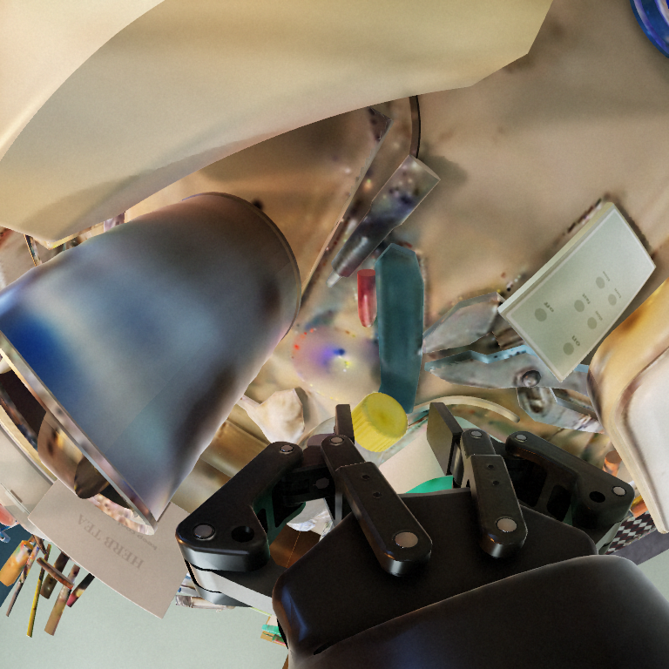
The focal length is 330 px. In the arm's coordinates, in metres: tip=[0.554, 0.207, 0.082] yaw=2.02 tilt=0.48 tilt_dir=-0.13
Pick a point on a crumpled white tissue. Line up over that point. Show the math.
Crumpled white tissue: pixel (274, 412)
Spot straight below the gripper: (395, 385)
Offset right in the image: about -0.078 m
Offset up in the image: about -0.042 m
Image right, in the arm's axes = (cos(yaw), sin(yaw)) = (cos(2.02), sin(2.02)) = (-0.434, 0.901)
Image up, in the arm's axes = (-sin(yaw), cos(yaw)) = (-0.901, -0.434)
Move = offset right * image right + offset up * image up = -0.078 * (-0.434, 0.901) + (-0.042) * (-0.901, -0.434) = (0.072, -0.052) m
New position = tip + move = (0.554, 0.207) + (0.072, -0.052) = (0.626, 0.155) m
Distance to move = sqrt(0.072^2 + (-0.052)^2) = 0.089 m
Lined up before the move (within 0.02 m)? 0.089 >= 0.02, so no
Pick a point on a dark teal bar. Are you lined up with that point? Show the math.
Dark teal bar: pixel (407, 346)
Spot straight below the gripper: (395, 385)
Offset right in the image: about 0.003 m
Offset up in the image: about 0.029 m
Image right, in the arm's axes = (cos(yaw), sin(yaw)) = (cos(2.02), sin(2.02)) = (-0.434, 0.901)
Image up, in the arm's axes = (-sin(yaw), cos(yaw)) = (-0.901, -0.434)
Move = offset right * image right + offset up * image up = 0.003 * (-0.434, 0.901) + 0.029 * (-0.901, -0.434) = (-0.027, -0.010) m
New position = tip + move = (0.554, 0.207) + (-0.027, -0.010) = (0.527, 0.197) m
Distance to move = sqrt((-0.027)^2 + (-0.010)^2) = 0.029 m
Lined up (within 0.02 m)? 0.029 >= 0.02, so no
